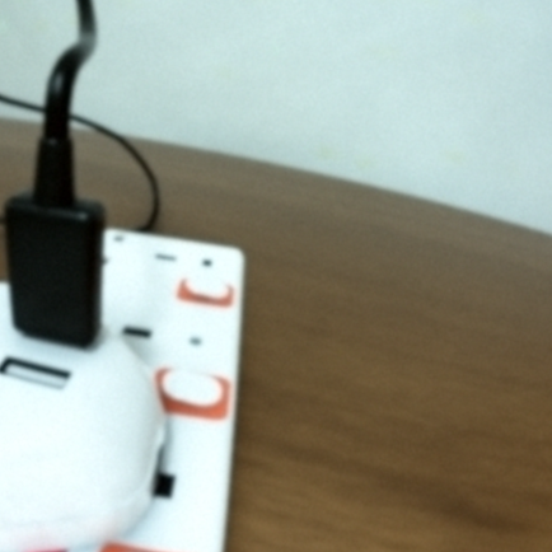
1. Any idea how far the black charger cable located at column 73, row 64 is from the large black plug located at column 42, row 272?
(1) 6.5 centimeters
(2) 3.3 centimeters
(2)
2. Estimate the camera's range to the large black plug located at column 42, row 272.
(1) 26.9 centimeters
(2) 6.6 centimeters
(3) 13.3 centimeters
(2)
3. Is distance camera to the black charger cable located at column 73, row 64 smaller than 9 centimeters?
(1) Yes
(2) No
(1)
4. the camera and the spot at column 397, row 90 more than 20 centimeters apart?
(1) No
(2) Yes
(2)
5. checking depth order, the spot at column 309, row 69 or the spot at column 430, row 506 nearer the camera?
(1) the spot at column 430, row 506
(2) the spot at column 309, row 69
(1)
